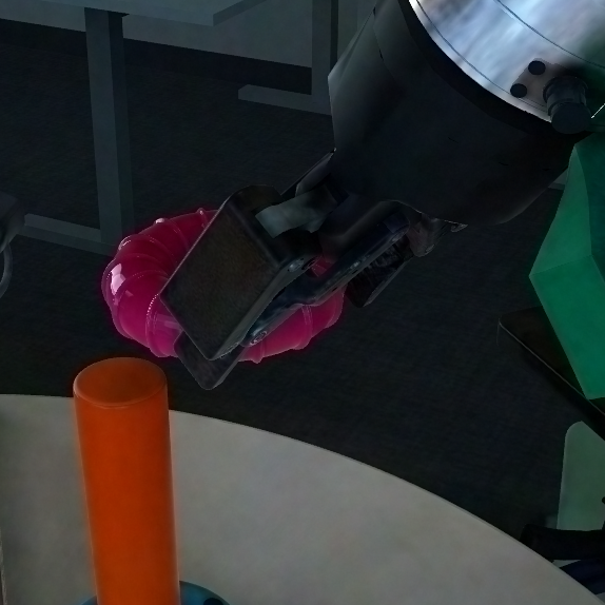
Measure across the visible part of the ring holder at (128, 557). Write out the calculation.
Physical size ≈ 3.8 cm
Edge pixels: (88, 524), (174, 514)
Size in pixels = sqrt((174 - 88)^2 + (524 - 514)^2) = 87 px
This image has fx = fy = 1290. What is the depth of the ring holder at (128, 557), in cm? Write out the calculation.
Depth = focal length * physical size / size in pixels = 1290 * 3.8 / 87 = 56.3 cm
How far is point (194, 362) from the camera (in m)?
0.460
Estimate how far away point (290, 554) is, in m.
0.745
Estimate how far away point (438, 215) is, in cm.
38.3
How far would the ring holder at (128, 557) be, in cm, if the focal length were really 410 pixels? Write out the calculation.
Depth = focal length * physical size / size in pixels = 410 * 3.8 / 87 = 17.9 cm
